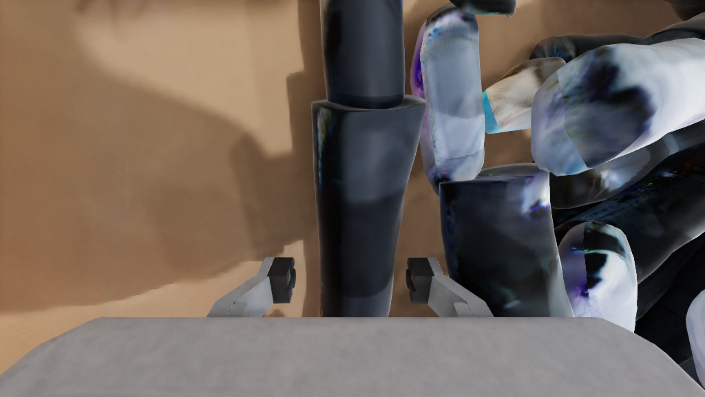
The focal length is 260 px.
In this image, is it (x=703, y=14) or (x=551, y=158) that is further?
(x=703, y=14)

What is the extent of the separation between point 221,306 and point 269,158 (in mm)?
71

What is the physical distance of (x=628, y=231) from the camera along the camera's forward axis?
0.173 meters

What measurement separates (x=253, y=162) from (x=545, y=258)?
5.63 inches

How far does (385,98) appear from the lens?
10.4cm

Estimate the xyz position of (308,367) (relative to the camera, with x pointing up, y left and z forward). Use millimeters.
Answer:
(-49, 13, 76)

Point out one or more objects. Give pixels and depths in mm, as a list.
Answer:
- strapped covered umbrella (361,202): 108 mm

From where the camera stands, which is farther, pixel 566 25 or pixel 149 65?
pixel 566 25

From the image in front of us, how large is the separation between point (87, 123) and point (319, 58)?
0.321ft

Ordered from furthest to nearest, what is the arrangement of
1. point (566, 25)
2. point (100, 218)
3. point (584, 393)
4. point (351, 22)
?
point (566, 25), point (100, 218), point (351, 22), point (584, 393)

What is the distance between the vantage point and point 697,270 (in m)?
0.192

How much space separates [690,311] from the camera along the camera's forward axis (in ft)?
0.376

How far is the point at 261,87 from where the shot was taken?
12.0 centimetres

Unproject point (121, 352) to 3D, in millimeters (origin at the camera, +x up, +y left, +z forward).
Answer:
(-47, 71, 80)

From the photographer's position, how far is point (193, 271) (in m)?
0.142

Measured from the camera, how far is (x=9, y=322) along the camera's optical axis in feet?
0.384

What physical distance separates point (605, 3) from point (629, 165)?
11.7 centimetres

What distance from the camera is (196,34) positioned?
0.103m
